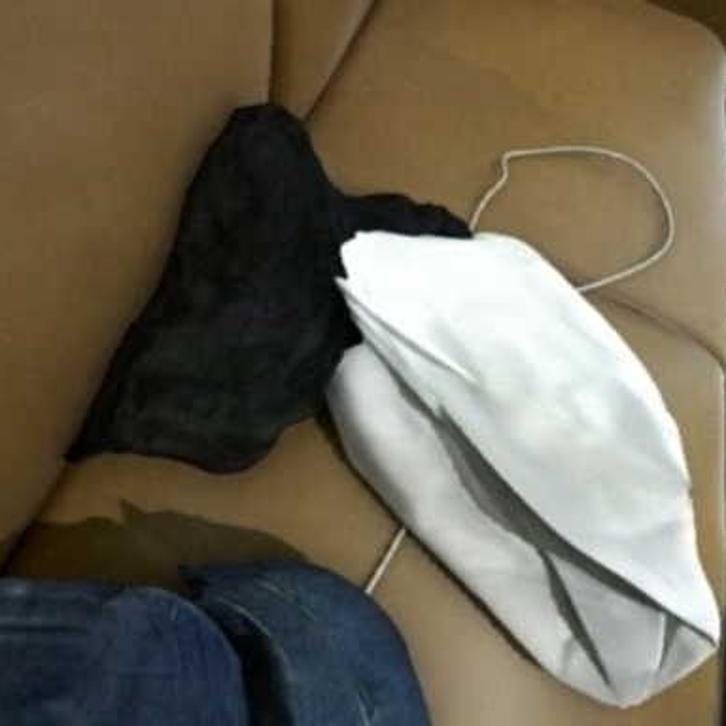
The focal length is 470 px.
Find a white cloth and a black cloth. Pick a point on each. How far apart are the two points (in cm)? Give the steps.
White cloth: pixel (507, 409), depth ≈ 25.5 cm
Black cloth: pixel (258, 191), depth ≈ 27.5 cm
Gap across the image ≈ 18.6 cm
Depth gap = 27.5 − 25.5 = 2.0 cm
Distance = √(gap across the image² + depth gap²) = √(18.6² + 2.0²) = 18.7 cm
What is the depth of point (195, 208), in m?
0.29
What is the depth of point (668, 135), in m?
0.57
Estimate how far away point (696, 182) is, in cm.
53.7
